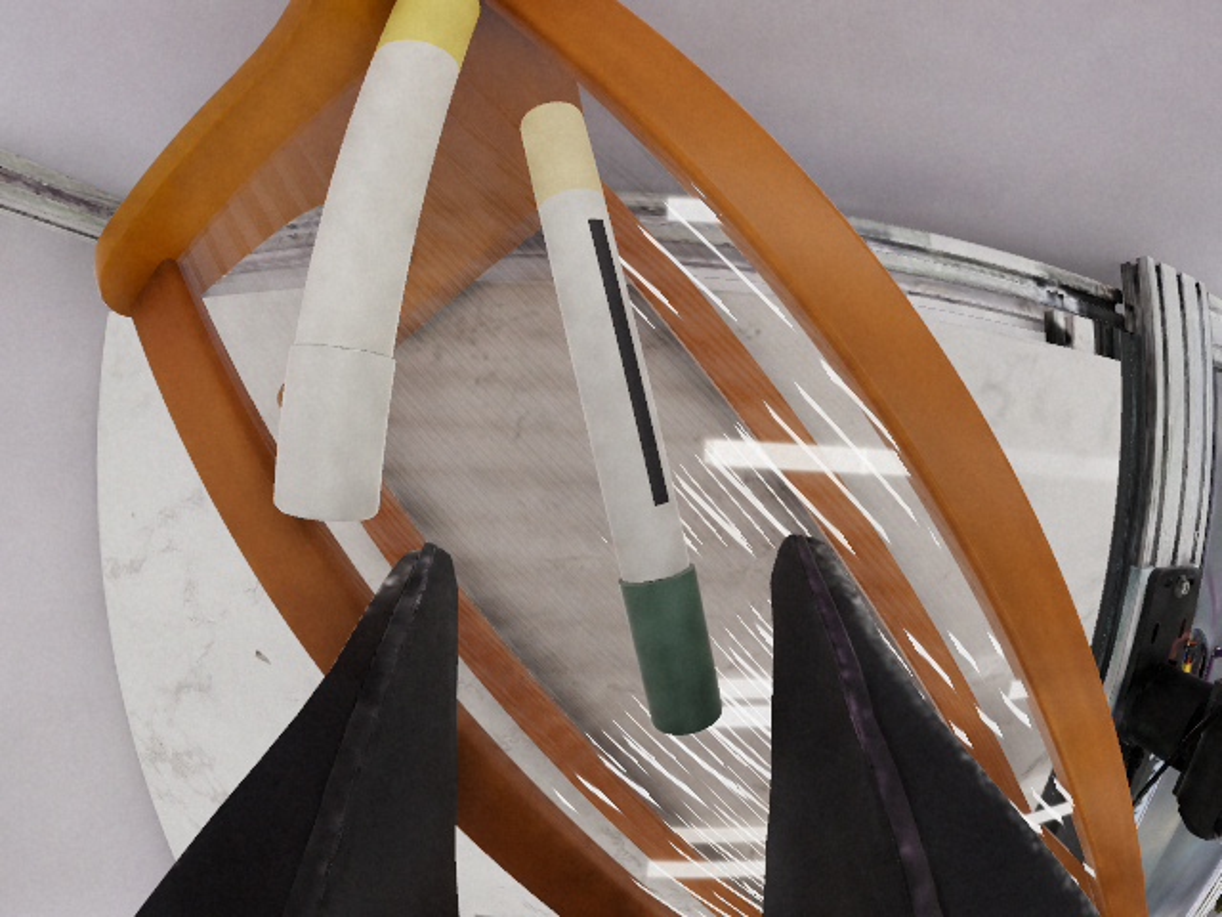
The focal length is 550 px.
Query: Before the grasp: does the green capped marker seen at (655, 511) fit within a 2.5 centimetres grip aperture? (yes/no)
Result: yes
Query: Say how far the white cylinder seen at (356, 253) is from the green capped marker seen at (655, 511). Roughly is fine.
Result: 7 centimetres
Query: Camera distance of the green capped marker seen at (655, 511)? Roughly is fine.
Result: 9 centimetres
